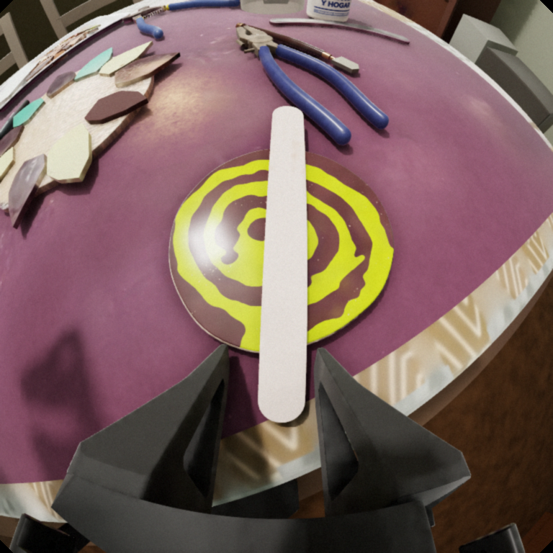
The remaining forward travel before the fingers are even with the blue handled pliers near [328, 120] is 8.7 centimeters.
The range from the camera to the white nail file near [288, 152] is 13.4 centimeters.
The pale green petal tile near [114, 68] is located 29.9 centimeters from the end effector's fingertips.
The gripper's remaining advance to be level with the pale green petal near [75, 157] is 7.5 centimeters.
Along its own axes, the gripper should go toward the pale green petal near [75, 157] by 14.1 centimeters left and 9.6 centimeters up.
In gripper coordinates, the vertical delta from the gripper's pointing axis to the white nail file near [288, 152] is 8.2 centimeters up.
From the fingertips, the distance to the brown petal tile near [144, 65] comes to 26.7 centimeters.
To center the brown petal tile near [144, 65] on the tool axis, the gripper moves 12.1 centimeters left and 18.1 centimeters up.
